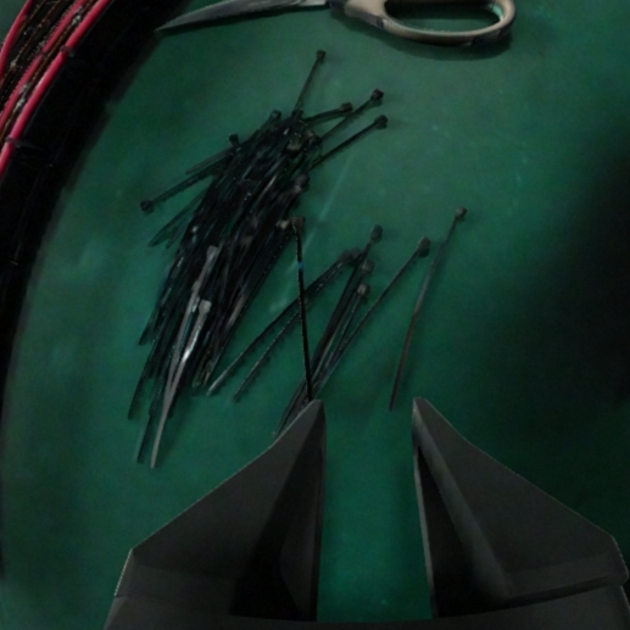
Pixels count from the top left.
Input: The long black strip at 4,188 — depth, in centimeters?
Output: 14.5
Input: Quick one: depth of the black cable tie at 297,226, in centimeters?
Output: 14.9
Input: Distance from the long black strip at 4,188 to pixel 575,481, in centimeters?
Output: 29.8
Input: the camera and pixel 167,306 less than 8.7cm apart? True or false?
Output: False
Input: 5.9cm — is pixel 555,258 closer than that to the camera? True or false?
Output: False
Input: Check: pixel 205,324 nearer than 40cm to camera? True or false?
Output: True
